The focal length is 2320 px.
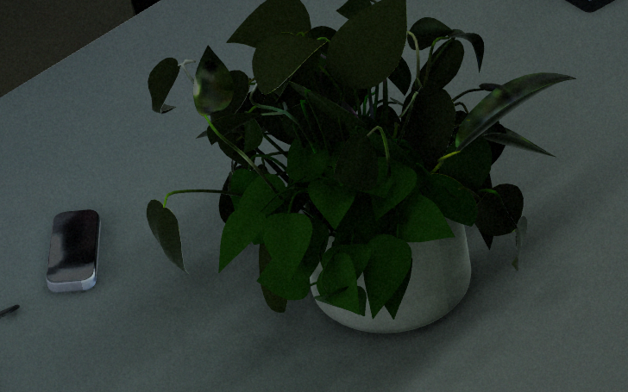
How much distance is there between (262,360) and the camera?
243.0cm

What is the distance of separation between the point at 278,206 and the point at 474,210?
201 mm

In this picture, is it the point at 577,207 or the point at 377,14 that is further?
the point at 577,207

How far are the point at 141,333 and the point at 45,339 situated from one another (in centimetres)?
10.5

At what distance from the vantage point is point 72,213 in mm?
2630

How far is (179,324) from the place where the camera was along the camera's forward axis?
8.166 feet

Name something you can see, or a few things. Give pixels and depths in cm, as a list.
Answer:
- green plant (342, 163): 219.8 cm

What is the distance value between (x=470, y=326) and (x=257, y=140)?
0.302 metres

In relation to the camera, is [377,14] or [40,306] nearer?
[377,14]

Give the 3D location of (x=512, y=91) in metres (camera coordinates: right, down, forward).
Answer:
(0.203, -0.106, 2.366)

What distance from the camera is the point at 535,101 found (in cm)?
272.9

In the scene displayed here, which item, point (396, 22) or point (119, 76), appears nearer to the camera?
point (396, 22)

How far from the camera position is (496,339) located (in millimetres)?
2418

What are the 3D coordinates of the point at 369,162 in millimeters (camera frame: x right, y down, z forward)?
(53, -32, 2214)

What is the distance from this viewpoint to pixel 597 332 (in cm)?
240.8

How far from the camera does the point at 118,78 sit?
112.43 inches

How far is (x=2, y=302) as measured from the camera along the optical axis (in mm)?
2548

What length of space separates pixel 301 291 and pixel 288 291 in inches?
0.65
